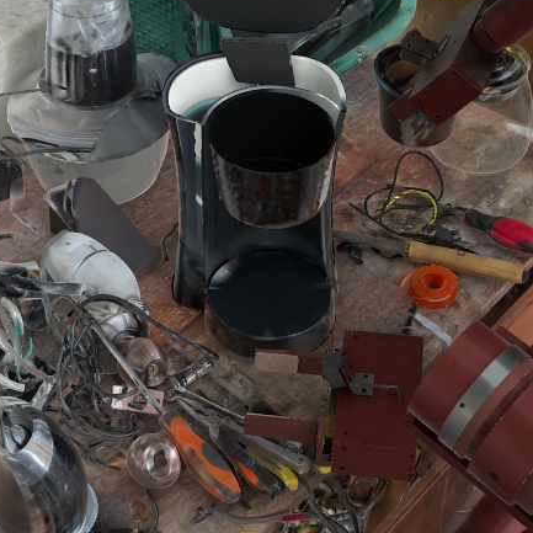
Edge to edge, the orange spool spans 0.05 m.
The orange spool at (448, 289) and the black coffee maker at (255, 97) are 0.32 m apart.
